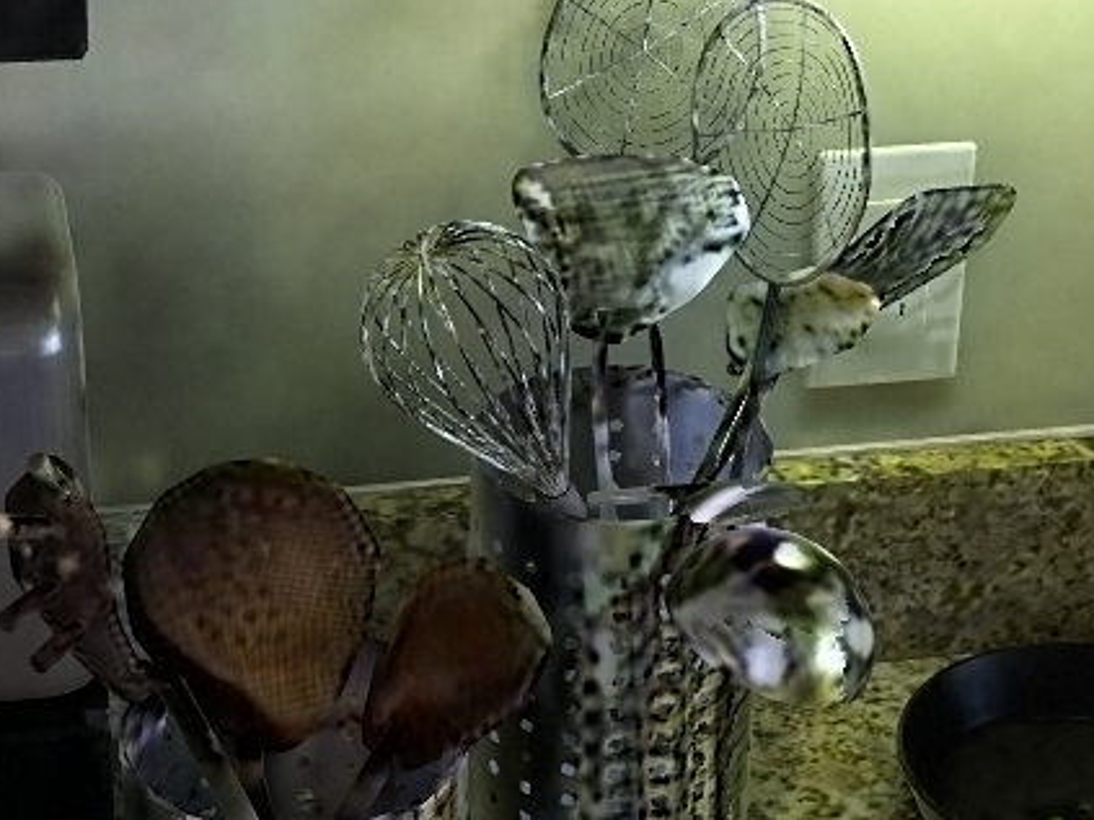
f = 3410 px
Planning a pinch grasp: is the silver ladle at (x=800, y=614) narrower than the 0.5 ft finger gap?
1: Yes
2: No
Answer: 1
